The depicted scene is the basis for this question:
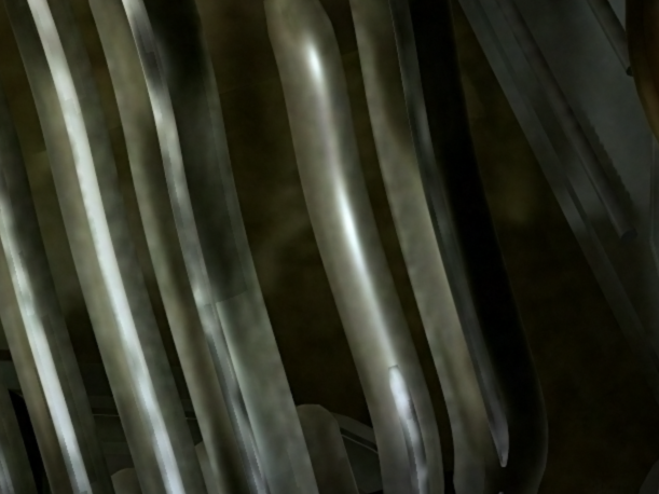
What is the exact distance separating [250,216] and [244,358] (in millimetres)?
346

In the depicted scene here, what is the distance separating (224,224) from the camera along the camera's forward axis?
517 mm

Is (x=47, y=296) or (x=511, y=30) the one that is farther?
(x=511, y=30)

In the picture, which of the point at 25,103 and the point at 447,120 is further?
the point at 25,103

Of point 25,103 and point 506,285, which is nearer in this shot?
point 506,285

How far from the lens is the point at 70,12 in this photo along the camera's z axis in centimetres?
53.2

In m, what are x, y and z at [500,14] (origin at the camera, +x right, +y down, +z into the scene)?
(0.052, -0.070, 0.907)

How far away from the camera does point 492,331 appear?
0.535 meters

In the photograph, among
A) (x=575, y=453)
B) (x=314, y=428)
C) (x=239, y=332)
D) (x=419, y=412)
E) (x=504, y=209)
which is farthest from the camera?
(x=504, y=209)

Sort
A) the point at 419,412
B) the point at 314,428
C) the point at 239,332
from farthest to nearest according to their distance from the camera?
the point at 314,428 → the point at 419,412 → the point at 239,332

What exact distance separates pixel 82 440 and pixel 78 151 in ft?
0.196

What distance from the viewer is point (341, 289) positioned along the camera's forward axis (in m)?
0.560

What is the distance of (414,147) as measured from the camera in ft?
1.739

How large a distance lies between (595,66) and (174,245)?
391 mm

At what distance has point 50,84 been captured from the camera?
1.726 feet

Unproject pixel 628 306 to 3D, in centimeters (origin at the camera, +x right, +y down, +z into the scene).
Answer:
(8.2, 1.6, 82.3)

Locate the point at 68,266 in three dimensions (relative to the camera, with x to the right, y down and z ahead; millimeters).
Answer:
(-74, 6, 855)

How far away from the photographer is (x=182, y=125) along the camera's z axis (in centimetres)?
50.3

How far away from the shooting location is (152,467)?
53.8 cm

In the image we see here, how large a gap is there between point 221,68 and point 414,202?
37.2 centimetres

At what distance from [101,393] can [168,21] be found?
1.078 feet

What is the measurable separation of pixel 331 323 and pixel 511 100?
0.089 m

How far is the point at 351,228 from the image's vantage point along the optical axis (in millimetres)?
556
